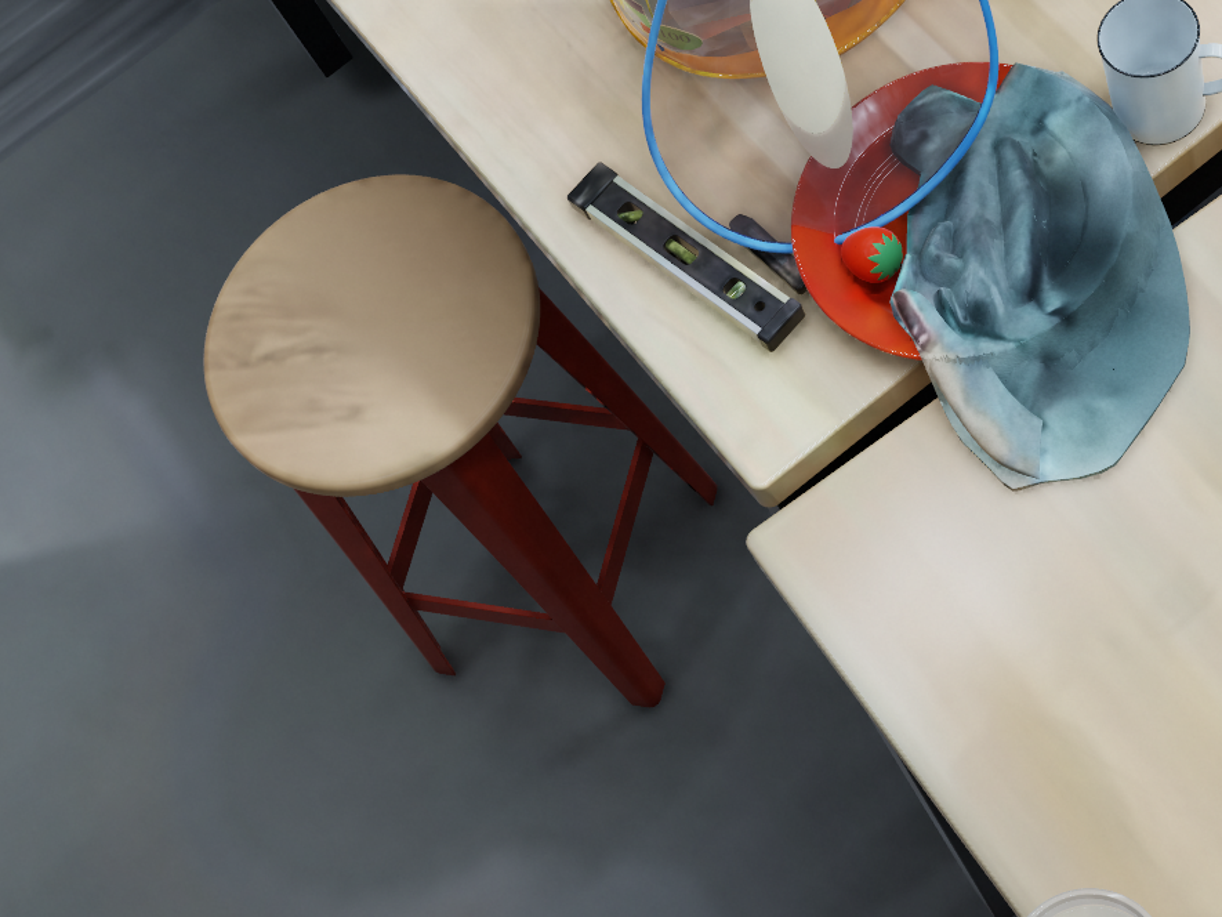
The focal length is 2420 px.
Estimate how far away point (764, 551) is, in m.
1.76
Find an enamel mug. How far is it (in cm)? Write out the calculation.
Location: (1172, 79)
Edge pixels: (1113, 106), (1199, 23)
Size in the image = √((1199 − 1113)² + (106 − 23)²) = 120 px
True size ≈ 9.1 cm
Depth = focal length × true size ÷ size in the image = 2420 × 9.1 ÷ 120 = 183.5 cm
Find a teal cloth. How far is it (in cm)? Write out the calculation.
Location: (1004, 265)
Edge pixels: (951, 424), (1142, 157)
Size in the image = √((1142 − 951)² + (424 − 157)²) = 328 px
True size ≈ 24.7 cm
Depth = focal length × true size ÷ size in the image = 2420 × 24.7 ÷ 328 = 182.2 cm
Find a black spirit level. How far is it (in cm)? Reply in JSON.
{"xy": [732, 276], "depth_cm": 184.0}
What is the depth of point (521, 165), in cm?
195.2
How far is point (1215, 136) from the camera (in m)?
1.81
